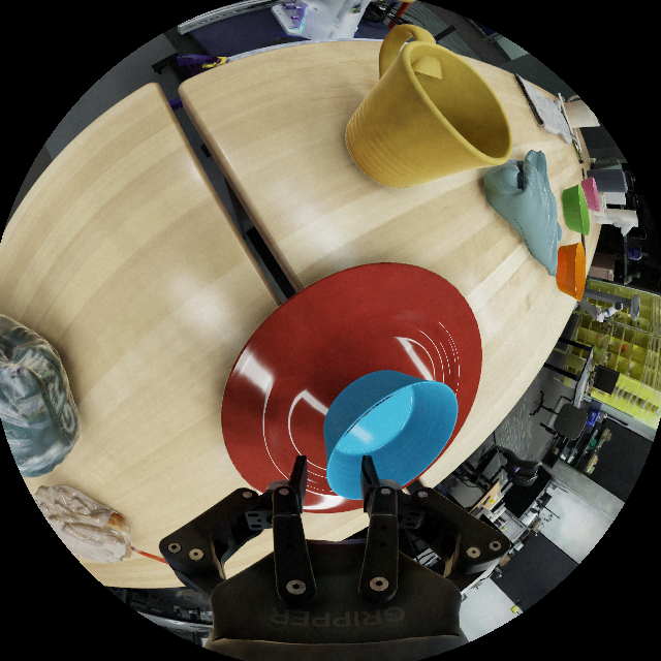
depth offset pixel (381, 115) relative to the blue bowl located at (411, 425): -4.7 inches.
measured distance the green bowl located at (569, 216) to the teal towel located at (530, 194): 13.3 inches.
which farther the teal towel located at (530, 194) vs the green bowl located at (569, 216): The green bowl.
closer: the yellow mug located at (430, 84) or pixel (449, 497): The yellow mug located at (430, 84).
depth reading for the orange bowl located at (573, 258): 9.5 inches.
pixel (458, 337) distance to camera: 7.8 inches.
